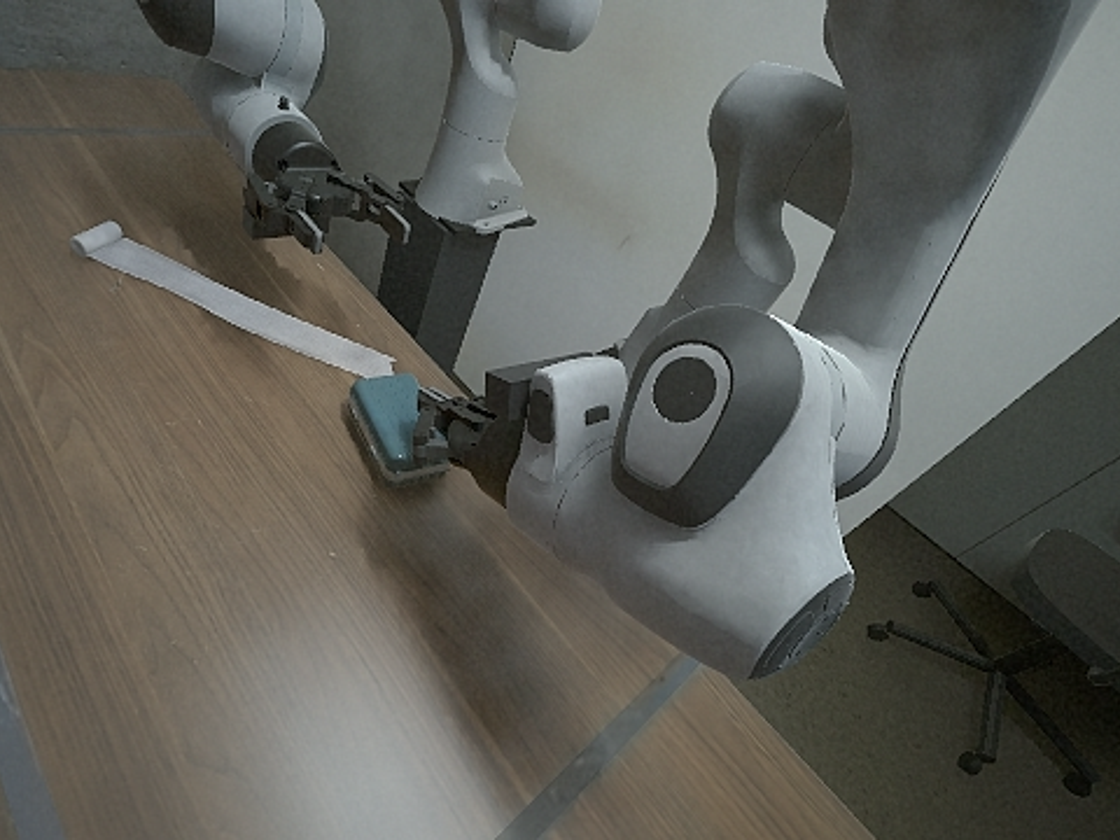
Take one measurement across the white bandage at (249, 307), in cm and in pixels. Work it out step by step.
True span ≈ 38.0 cm
Opposite edges: (83, 233), (391, 370)
Span in pixels = √((391 - 83)² + (370 - 233)²) = 337 px
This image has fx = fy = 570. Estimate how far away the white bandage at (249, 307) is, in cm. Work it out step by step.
Depth = focal length · true span / span in pixels = 570 · 38.0 / 337 = 64.3 cm
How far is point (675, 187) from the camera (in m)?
1.22
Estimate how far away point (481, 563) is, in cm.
51.9
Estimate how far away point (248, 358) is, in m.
0.61
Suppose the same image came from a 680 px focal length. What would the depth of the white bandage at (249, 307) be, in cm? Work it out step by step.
Depth = focal length · true span / span in pixels = 680 · 38.0 / 337 = 76.7 cm
